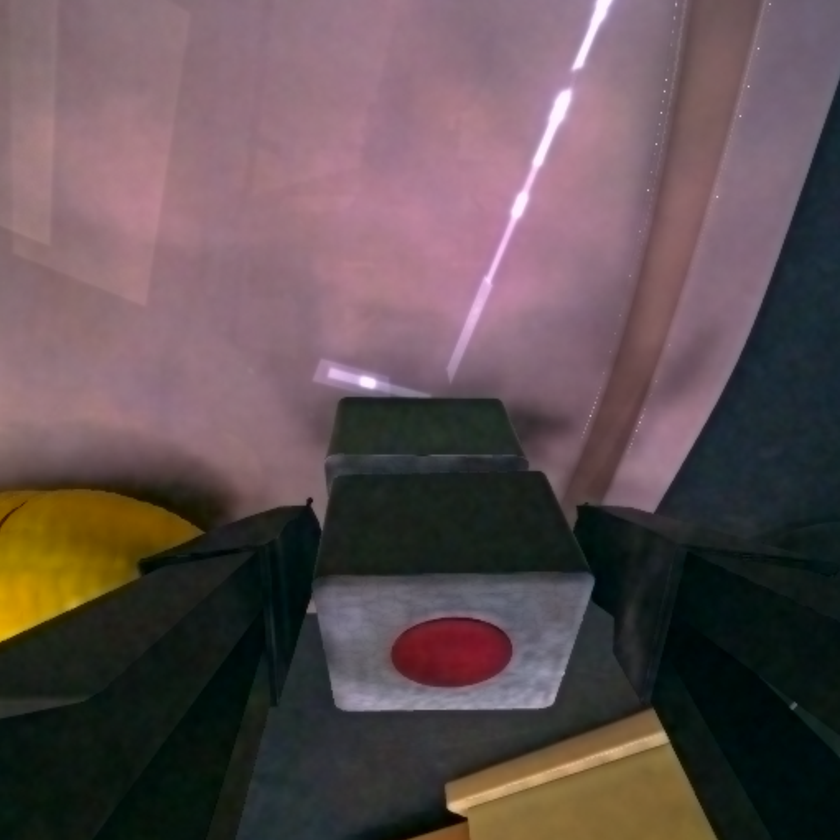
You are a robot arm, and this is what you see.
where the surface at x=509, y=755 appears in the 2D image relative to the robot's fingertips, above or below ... Below.
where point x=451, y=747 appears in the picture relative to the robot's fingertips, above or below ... Below.
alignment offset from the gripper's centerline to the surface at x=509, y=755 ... Right by 4.3 cm, down by 15.2 cm.
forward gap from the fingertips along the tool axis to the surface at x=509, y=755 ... 7.8 cm.
